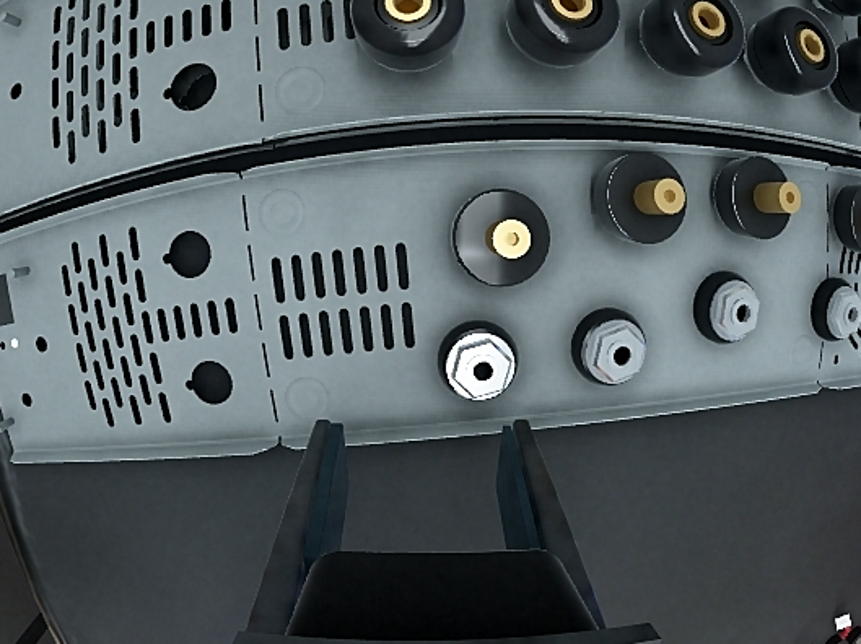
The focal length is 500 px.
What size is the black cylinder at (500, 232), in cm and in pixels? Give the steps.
Physical size ≈ 3.1 cm
Endpoints: (500, 188), (500, 285)
Apparent size = 285 - 188 = 97 px
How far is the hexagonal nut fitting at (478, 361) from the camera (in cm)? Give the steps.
Physical size ≈ 2.9 cm
Endpoints: (436, 361), (519, 361)
Apparent size = 519 - 436 = 83 px
Depth = focal length × physical size / apparent size = 500 × 2.9 / 83 = 17.5 cm
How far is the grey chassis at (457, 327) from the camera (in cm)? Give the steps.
Physical size ≈ 10.7 cm
Endpoints: (440, 143), (467, 435)
Apparent size = √((467 - 440)² + (435 - 143)²) = 293 px
Depth = focal length × physical size / apparent size = 500 × 10.7 / 293 = 18.3 cm
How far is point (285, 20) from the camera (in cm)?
14.5
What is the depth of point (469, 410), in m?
0.19
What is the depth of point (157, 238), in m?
0.17
